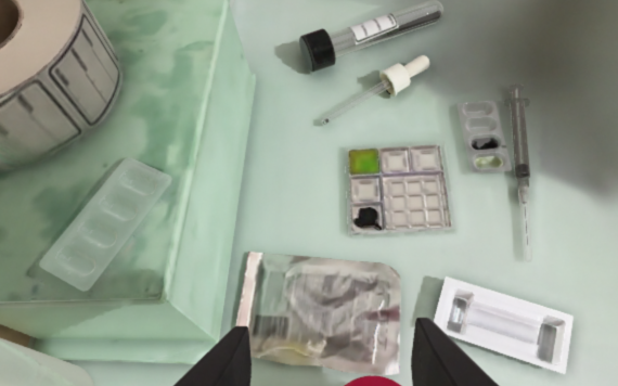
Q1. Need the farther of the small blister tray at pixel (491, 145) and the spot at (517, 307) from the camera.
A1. the small blister tray at pixel (491, 145)

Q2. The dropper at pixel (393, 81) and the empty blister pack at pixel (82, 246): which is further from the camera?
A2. the dropper

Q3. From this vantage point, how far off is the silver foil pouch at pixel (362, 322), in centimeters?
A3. 31.8 centimetres

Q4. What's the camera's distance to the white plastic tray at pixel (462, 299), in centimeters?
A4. 32.2 centimetres

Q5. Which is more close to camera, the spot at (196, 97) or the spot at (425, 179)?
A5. the spot at (196, 97)

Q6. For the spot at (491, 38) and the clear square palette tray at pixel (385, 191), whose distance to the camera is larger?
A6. the spot at (491, 38)

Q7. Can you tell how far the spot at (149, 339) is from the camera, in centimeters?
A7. 32.8 centimetres

